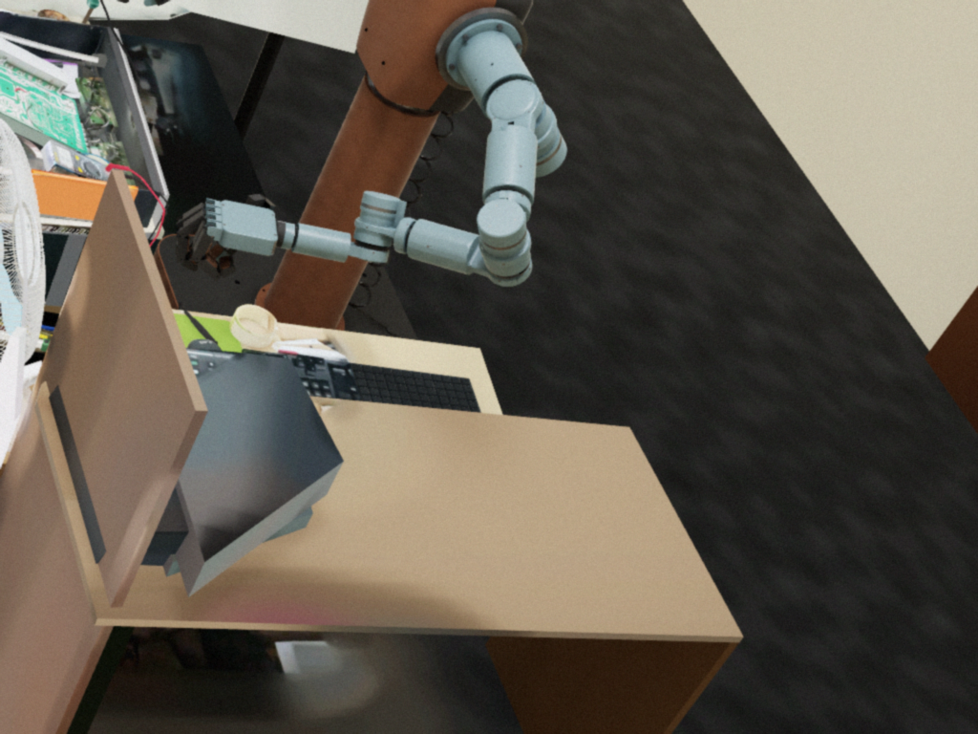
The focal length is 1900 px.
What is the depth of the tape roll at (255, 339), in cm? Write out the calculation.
True span: about 7.7 cm
Edge pixels: (233, 315), (273, 336)
Span in the image = sqrt((273 - 233)^2 + (336 - 315)^2) = 45 px
Distance = focal length * true span / span in the image = 1900 * 7.7 / 45 = 325.1 cm
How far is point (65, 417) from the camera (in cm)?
282.9
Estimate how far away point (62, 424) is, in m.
2.835
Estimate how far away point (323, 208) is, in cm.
364.7
